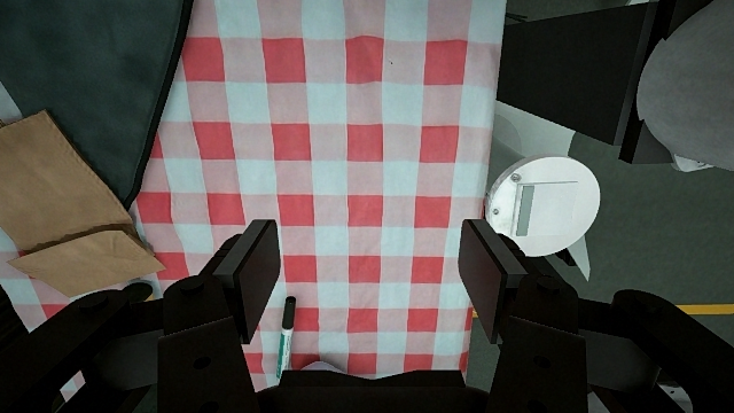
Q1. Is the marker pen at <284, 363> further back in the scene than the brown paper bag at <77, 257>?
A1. Yes.

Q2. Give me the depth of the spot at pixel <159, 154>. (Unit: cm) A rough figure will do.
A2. Around 40 cm.

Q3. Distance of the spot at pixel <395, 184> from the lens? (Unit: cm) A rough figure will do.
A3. Around 41 cm.

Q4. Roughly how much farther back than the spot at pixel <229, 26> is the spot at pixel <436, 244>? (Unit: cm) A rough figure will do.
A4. Around 10 cm.

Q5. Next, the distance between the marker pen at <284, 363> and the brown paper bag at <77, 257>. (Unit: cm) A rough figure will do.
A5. Around 29 cm.

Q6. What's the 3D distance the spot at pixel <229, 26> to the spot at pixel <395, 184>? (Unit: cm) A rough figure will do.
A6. Around 23 cm.

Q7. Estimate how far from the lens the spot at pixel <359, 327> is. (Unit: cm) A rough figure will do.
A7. Around 50 cm.

